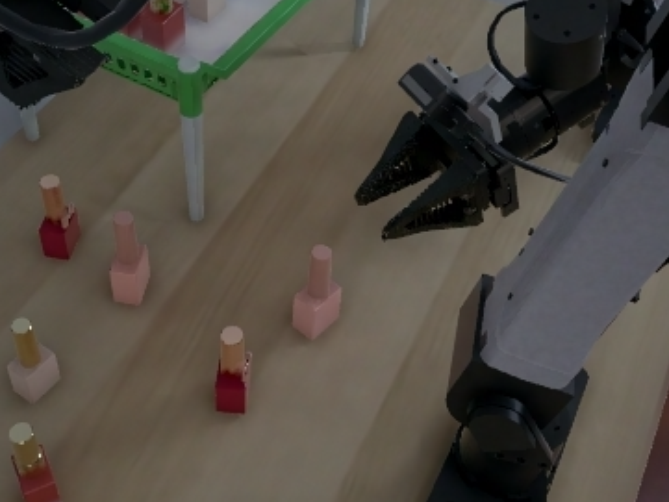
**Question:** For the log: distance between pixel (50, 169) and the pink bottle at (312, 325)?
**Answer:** ~294 millimeters

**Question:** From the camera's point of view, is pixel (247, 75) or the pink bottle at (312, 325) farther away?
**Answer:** pixel (247, 75)

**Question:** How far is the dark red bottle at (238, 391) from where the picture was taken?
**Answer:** ~692 millimeters

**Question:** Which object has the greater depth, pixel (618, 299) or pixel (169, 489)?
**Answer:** pixel (169, 489)

